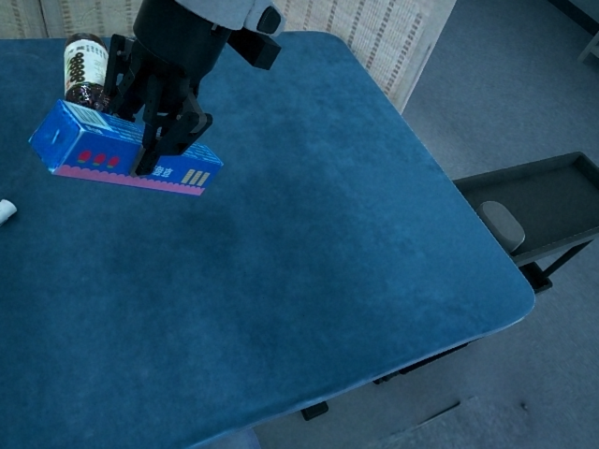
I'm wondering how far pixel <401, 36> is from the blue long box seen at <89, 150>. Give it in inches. 27.9 inches
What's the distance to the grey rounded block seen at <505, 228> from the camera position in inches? 32.4 inches
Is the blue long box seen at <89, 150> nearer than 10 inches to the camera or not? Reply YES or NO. NO
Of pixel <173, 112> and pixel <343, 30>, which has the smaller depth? pixel <173, 112>
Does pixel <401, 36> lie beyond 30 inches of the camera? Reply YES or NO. YES
